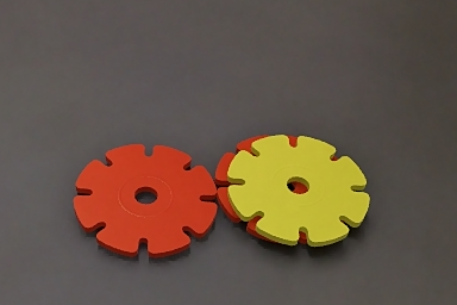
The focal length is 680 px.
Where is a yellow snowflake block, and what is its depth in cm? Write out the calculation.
Pixel: (315, 156)
Endpoints: (229, 187), (368, 194)
Apparent span = √((368 − 229)² + (194 − 187)²) = 139 px
Actual span ≈ 3.3 cm
Distance from the camera = focal length × actual span / apparent span = 680 × 3.3 / 139 = 16.1 cm
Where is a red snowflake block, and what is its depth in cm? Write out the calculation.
Pixel: (141, 175)
Endpoints: (75, 197), (216, 204)
Apparent span = √((216 − 75)² + (204 − 197)²) = 141 px
Actual span ≈ 3.2 cm
Distance from the camera = focal length × actual span / apparent span = 680 × 3.2 / 141 = 15.4 cm
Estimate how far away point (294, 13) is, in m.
0.208
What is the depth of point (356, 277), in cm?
15.0
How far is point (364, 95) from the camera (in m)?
0.187
